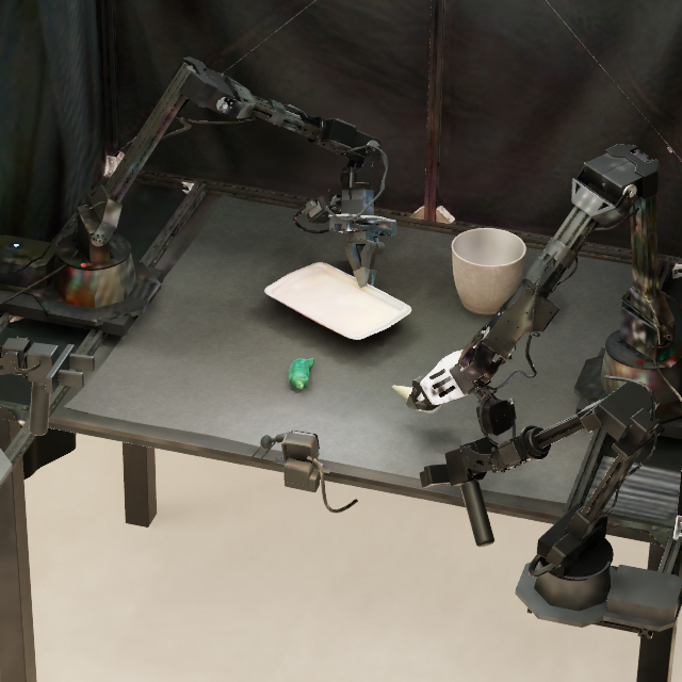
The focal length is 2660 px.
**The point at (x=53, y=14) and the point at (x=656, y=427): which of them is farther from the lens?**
point at (x=53, y=14)

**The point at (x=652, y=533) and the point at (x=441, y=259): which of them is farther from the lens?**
point at (x=441, y=259)

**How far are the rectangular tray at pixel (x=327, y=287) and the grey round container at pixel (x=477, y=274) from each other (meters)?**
0.26

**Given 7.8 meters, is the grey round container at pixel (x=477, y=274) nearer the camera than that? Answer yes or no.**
yes

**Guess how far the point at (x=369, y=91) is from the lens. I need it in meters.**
4.67

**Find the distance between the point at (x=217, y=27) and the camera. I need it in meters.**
4.66

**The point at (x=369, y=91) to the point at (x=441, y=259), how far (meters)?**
0.32

